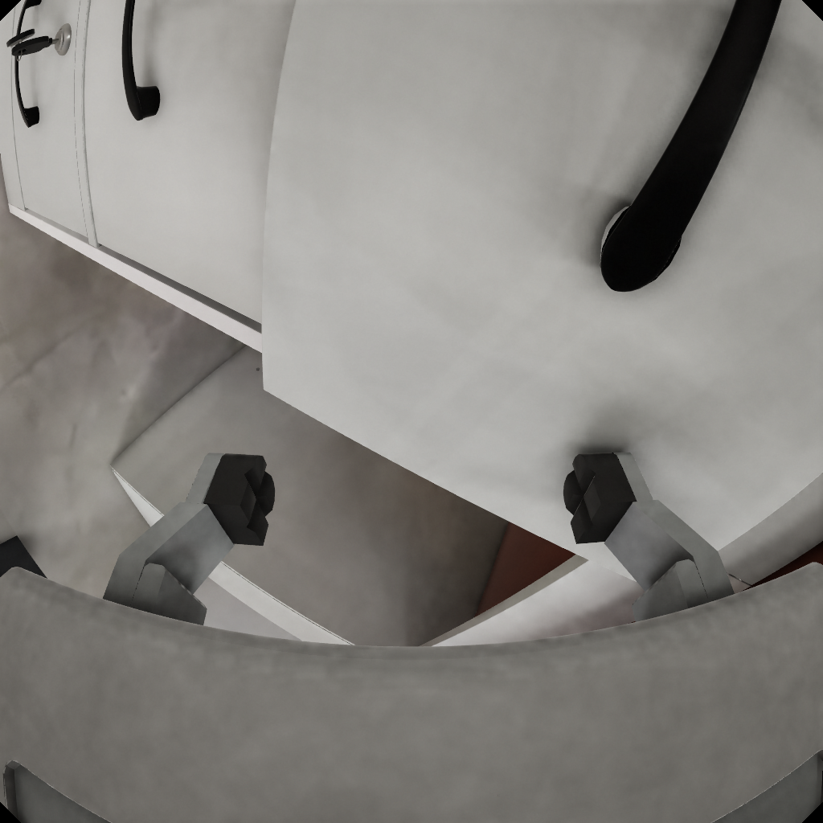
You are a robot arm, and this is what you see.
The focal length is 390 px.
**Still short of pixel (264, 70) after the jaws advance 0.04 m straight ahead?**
yes

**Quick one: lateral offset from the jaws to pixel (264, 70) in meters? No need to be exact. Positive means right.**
-0.05

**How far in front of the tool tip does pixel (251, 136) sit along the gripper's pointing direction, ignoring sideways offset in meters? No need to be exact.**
0.08

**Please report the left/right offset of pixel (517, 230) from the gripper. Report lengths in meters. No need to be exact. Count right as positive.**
0.02

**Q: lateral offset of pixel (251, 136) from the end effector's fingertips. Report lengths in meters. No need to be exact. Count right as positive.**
-0.06

